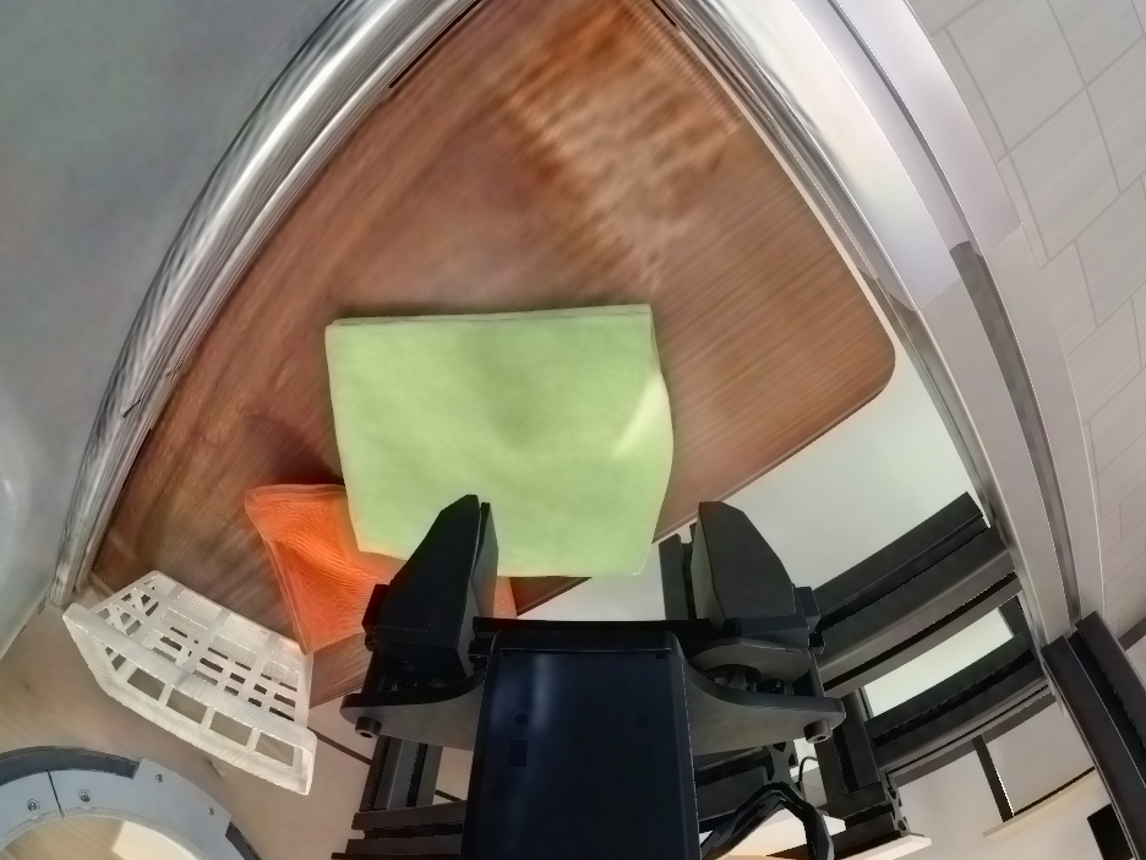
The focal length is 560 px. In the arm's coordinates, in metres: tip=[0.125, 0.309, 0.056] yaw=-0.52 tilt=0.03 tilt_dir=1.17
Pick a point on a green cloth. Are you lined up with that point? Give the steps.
Green cloth: at (549, 377)
Where the gripper would land: (595, 449)
Offset right in the picture ~ -0.013 m
Offset up in the picture ~ 0.023 m
Picture right, in the arm's axes = (cos(yaw), sin(yaw)) = (cos(-0.52), sin(-0.52)) = (0.868, -0.497)
Picture up, in the arm's axes = (-sin(yaw), cos(yaw)) = (0.497, 0.868)
Move = offset right * picture right + offset up * picture up = -0.013 * (0.868, -0.497) + 0.023 * (0.497, 0.868) = (0.000, 0.026) m
New position = tip + move = (0.125, 0.309) + (0.000, 0.026) = (0.125, 0.335) m
Distance to move = sqrt(0.000**2 + 0.026**2) = 0.026 m
Lined up (within 0.02 m)? 0.026 >= 0.02, so no
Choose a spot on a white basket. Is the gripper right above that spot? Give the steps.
White basket: at (278, 652)
Where the gripper would land: (595, 449)
Offset right in the picture ~ -0.182 m
Offset up in the picture ~ -0.161 m
Picture right, in the arm's axes = (cos(yaw), sin(yaw)) = (cos(-0.52), sin(-0.52)) = (0.868, -0.497)
Picture up, in the arm's axes = (-sin(yaw), cos(yaw)) = (0.497, 0.868)
Move = offset right * picture right + offset up * picture up = -0.182 * (0.868, -0.497) + (-0.161) * (0.497, 0.868) = (-0.238, -0.049) m
New position = tip + move = (0.125, 0.309) + (-0.238, -0.049) = (-0.113, 0.260) m
Distance to move = sqrt((-0.238)**2 + (-0.049)**2) = 0.243 m
Lined up (within 0.02 m)? 0.243 >= 0.02, so no
